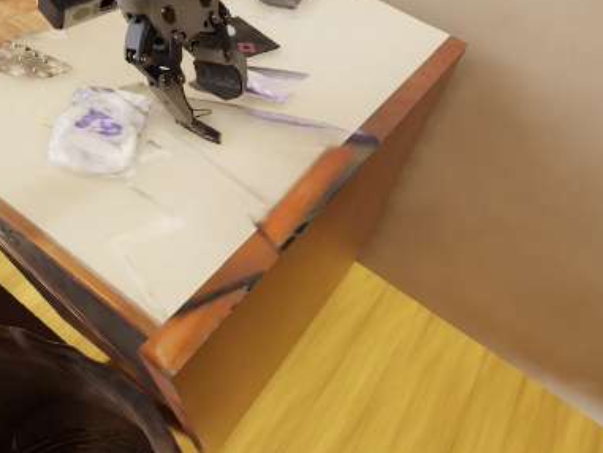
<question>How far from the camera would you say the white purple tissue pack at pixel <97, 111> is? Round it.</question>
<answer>39 centimetres</answer>
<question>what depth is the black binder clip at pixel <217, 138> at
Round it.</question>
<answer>39 centimetres</answer>
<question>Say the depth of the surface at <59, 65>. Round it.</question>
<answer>42 centimetres</answer>
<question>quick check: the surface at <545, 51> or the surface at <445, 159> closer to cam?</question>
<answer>the surface at <545, 51></answer>
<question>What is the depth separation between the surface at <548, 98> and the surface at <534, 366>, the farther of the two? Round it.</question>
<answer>44 centimetres</answer>
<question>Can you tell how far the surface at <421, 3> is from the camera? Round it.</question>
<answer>63 centimetres</answer>
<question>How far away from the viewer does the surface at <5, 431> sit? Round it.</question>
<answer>81 centimetres</answer>
